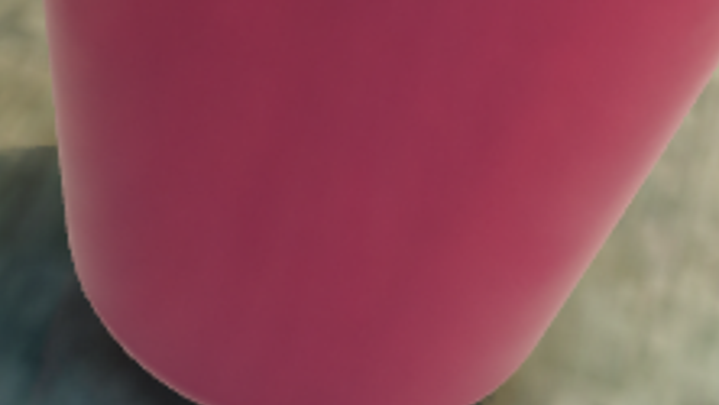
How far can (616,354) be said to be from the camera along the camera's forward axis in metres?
0.20

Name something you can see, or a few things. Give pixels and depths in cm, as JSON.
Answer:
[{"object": "pink plastic cup", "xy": [387, 140], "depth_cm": 13.3}]

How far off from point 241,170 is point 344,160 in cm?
1.0

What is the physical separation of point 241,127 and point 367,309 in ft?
0.08

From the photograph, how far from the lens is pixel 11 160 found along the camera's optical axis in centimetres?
20.2

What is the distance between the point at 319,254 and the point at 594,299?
68mm

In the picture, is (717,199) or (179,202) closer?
(179,202)

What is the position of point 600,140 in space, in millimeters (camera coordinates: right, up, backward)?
(21, 5, -140)

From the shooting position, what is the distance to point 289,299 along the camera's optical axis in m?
0.15

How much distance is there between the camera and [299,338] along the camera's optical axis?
0.513ft

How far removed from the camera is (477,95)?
12.9 centimetres

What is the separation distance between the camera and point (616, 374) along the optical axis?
7.68 inches

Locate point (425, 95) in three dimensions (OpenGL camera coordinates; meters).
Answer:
(0.005, 0.009, -0.129)

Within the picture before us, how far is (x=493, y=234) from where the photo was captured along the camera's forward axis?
0.14 meters

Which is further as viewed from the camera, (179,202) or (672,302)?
(672,302)

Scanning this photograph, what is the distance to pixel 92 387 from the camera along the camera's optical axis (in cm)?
17.8
